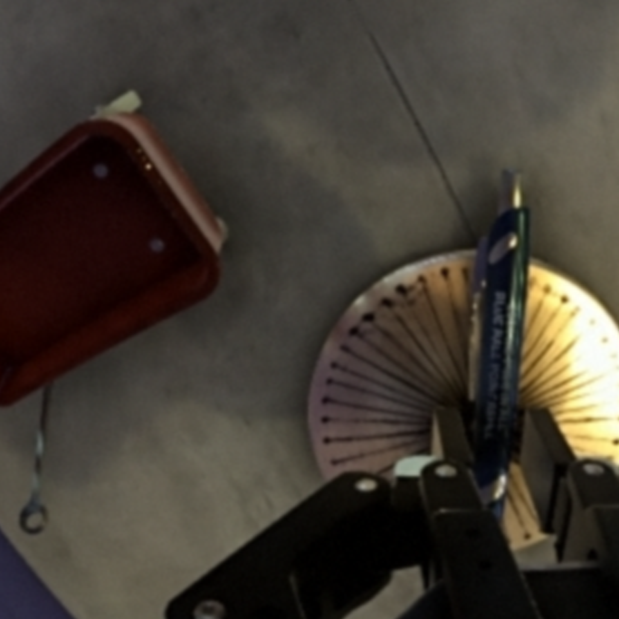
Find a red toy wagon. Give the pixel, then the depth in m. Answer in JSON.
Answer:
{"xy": [106, 244], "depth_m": 0.146}

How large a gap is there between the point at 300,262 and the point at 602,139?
0.096m

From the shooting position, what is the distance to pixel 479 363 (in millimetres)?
155

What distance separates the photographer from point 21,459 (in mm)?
203

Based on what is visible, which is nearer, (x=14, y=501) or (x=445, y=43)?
(x=445, y=43)

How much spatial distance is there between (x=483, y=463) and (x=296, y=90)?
0.121m

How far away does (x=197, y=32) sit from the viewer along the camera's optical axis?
0.518 ft

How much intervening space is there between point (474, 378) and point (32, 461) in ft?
0.548

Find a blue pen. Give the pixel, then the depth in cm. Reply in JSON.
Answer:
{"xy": [510, 280], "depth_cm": 14.3}

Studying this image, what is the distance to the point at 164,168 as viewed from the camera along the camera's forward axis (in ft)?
0.404

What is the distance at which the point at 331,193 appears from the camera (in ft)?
0.537

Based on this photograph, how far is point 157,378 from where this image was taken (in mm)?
186

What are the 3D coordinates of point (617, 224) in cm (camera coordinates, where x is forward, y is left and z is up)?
(15.2, -8.9, 2.8)

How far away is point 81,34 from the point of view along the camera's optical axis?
162 mm

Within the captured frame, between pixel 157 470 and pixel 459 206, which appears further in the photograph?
pixel 157 470

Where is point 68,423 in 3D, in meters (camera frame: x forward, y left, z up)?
(0.195, 0.089, -0.038)

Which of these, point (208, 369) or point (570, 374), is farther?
point (208, 369)

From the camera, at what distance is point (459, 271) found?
0.510 feet

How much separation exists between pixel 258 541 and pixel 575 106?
14.1 centimetres
